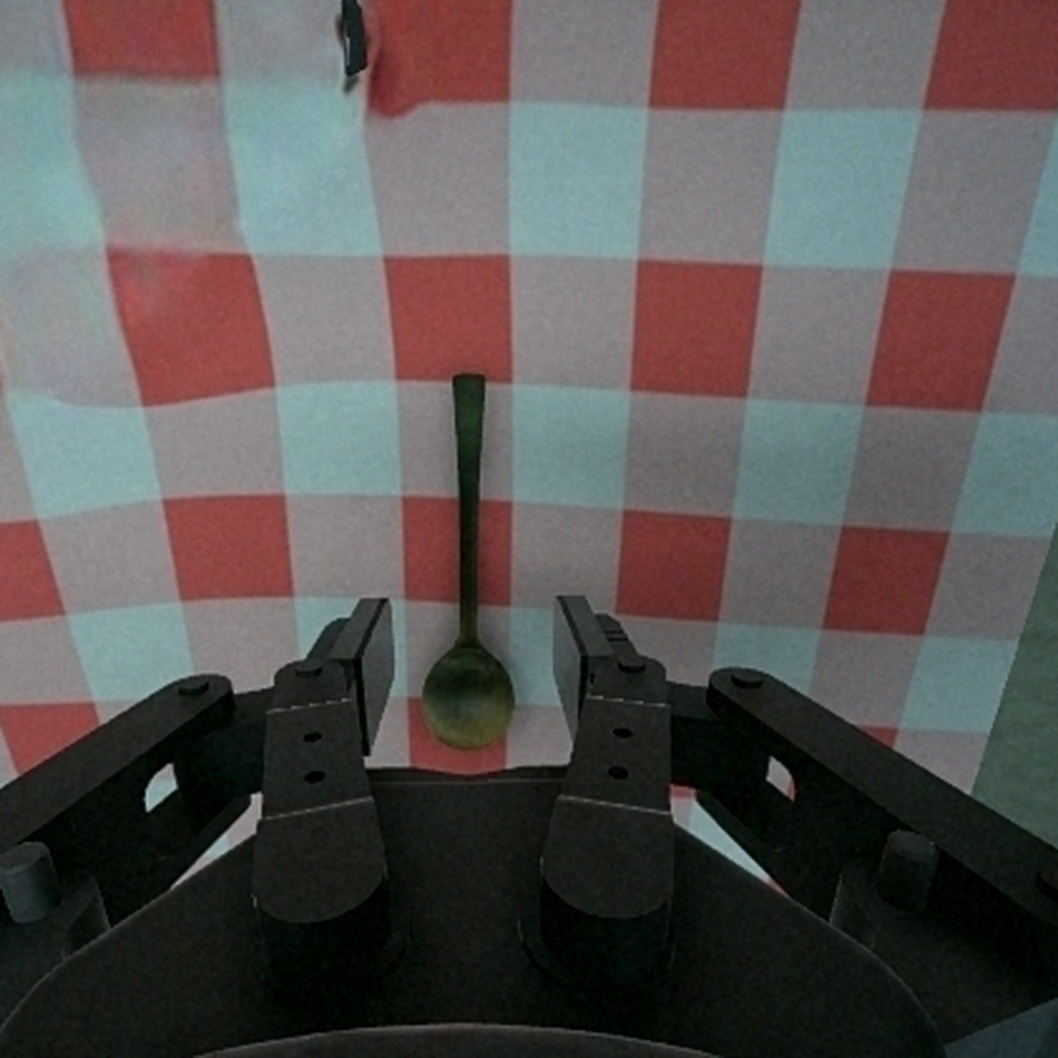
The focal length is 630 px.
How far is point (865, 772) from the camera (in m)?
0.083
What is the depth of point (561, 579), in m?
0.232
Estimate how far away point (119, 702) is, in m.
0.251
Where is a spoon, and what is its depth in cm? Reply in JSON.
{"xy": [476, 687], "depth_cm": 24.6}
